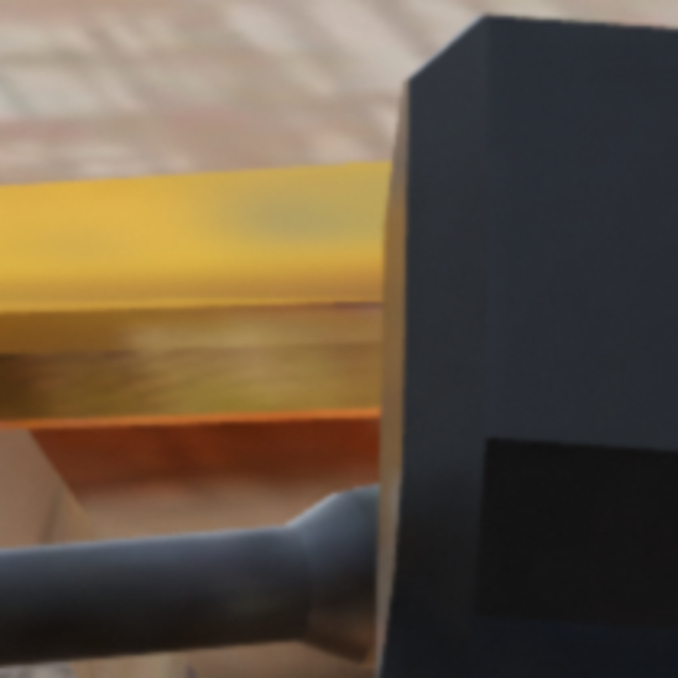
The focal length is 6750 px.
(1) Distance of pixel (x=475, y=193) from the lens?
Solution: 50.3 centimeters.
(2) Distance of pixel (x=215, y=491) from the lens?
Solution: 73.3 centimeters.
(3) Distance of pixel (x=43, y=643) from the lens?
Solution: 66.9 centimeters.
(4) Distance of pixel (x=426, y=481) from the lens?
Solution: 48.9 centimeters.
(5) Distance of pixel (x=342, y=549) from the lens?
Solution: 67.7 centimeters.
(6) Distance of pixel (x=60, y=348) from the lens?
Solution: 72.1 centimeters.
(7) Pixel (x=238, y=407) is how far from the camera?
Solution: 72.9 centimeters.
